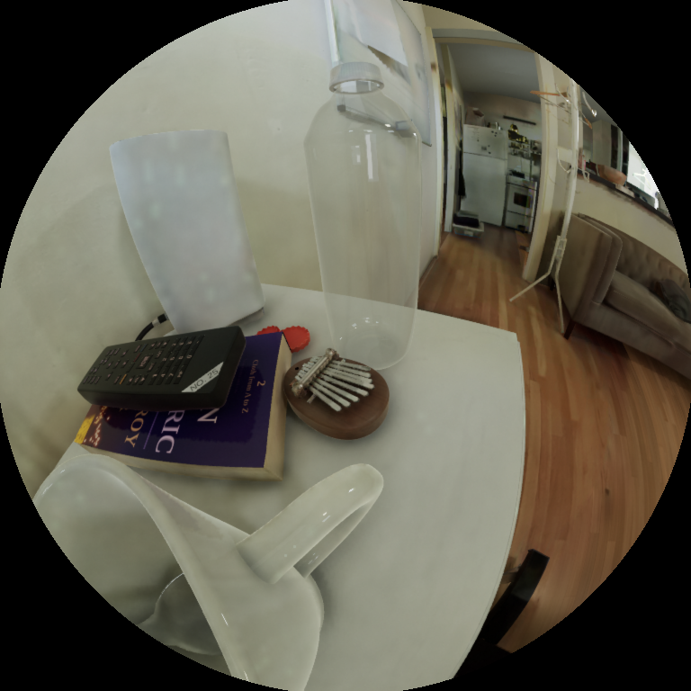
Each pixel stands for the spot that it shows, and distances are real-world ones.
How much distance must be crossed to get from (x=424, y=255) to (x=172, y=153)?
164.7cm

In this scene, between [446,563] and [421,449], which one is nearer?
[446,563]

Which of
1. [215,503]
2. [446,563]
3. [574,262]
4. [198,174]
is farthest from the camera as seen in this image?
[574,262]

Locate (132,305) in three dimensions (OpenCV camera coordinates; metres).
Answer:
(-0.262, -0.049, 0.212)

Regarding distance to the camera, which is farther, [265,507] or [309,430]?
[309,430]

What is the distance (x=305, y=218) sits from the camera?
1.471 ft

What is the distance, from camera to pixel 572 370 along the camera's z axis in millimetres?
849

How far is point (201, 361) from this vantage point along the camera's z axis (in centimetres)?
11.9

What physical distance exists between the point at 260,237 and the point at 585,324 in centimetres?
162.1

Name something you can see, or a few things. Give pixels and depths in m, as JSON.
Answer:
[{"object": "brown kalimba", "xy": [352, 403], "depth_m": 0.137}, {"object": "clear bottle", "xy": [370, 239], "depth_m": 0.107}, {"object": "red discs", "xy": [296, 344], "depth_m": 0.201}, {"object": "white router box", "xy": [160, 195], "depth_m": 0.120}]

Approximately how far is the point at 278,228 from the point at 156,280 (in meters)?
0.29

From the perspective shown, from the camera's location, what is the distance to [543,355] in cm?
95.3

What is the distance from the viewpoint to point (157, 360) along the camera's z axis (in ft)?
0.40

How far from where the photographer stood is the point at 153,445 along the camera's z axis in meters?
0.10

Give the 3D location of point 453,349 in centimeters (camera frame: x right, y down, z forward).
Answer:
(9.0, 0.3, 18.6)

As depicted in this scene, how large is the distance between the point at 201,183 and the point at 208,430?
0.18 meters

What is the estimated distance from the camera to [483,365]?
0.555 feet

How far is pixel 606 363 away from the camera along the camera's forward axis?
821 millimetres
